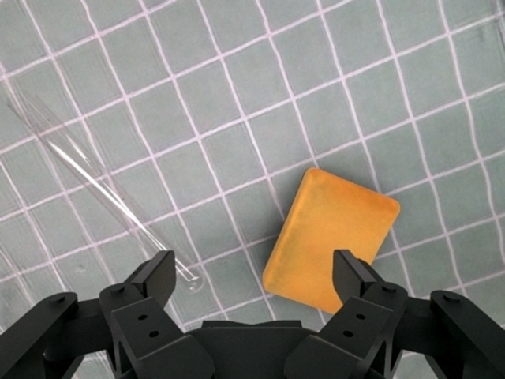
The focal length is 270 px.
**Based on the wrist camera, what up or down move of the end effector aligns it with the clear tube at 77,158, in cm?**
up by 5.6

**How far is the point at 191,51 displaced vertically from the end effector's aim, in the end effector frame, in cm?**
up by 13.3

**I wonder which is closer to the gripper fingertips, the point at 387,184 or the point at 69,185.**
point at 387,184

